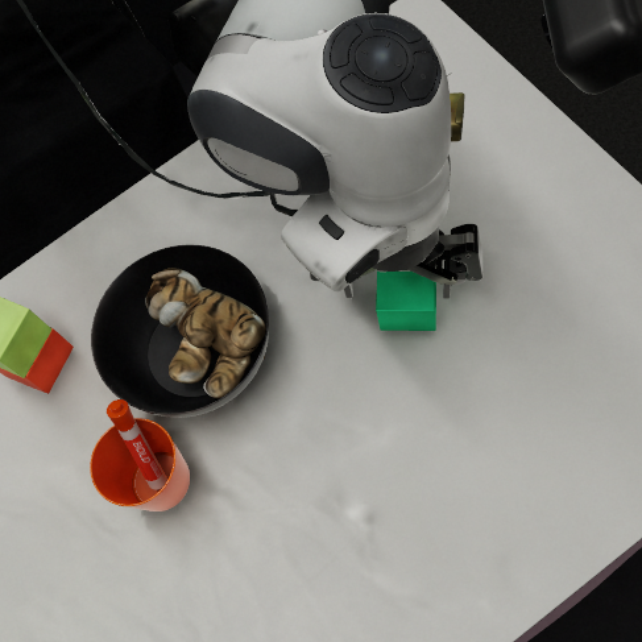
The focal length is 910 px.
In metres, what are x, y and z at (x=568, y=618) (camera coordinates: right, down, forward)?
(0.453, 0.545, 1.671)

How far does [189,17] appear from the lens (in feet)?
4.342

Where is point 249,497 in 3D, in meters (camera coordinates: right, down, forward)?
(-0.066, 0.163, 0.838)

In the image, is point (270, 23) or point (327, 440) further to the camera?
point (327, 440)

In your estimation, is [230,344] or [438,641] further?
[230,344]

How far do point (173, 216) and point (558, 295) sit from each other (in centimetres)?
40.3

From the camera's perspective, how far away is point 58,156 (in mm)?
966

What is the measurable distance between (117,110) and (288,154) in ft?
1.509

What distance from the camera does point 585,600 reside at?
1.678m

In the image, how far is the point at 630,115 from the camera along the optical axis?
203.9 cm

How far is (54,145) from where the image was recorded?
0.960m

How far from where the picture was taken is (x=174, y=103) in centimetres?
102.3

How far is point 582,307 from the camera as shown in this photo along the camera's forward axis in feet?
2.826

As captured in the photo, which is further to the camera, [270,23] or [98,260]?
[98,260]

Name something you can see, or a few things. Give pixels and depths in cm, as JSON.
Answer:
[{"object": "red marker", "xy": [154, 471], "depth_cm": 82.3}, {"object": "plush tiger", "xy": [233, 335], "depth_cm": 81.3}, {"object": "green cube", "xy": [21, 331], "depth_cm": 82.3}, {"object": "red cube", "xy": [56, 347], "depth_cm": 88.7}]

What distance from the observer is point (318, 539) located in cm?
81.5

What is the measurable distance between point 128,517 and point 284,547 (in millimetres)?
151

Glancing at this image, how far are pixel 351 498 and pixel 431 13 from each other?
0.545 metres
